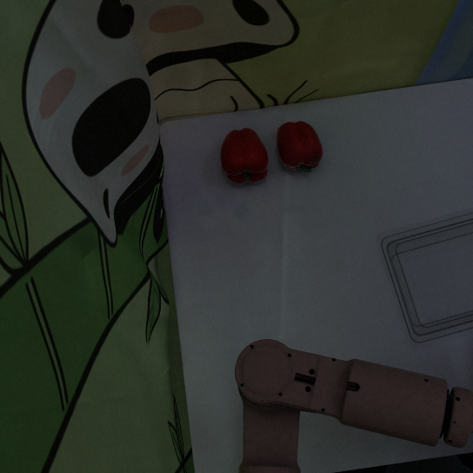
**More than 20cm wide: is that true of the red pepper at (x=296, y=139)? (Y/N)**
N.

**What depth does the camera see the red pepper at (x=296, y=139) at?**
108.1cm.

